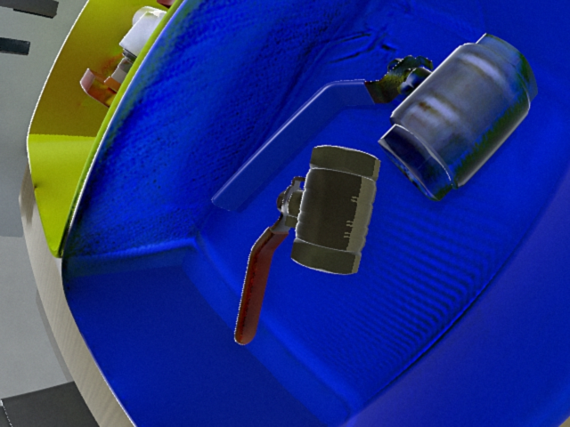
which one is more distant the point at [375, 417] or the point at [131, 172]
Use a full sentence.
Looking at the point at [375, 417] and the point at [131, 172], the one further back is the point at [131, 172].
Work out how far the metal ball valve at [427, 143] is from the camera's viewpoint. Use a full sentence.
The z-distance from the camera to the metal ball valve at [427, 143] is 8.8 cm.
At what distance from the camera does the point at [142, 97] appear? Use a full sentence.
The point at [142, 97] appears at a camera distance of 10.9 cm.
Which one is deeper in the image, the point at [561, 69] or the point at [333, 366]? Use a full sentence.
Of the two, the point at [333, 366] and the point at [561, 69], the farther is the point at [333, 366].
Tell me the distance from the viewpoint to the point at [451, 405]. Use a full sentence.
As far as I can tell, the point at [451, 405] is 7.1 cm from the camera.
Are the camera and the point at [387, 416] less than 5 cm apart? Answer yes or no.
no
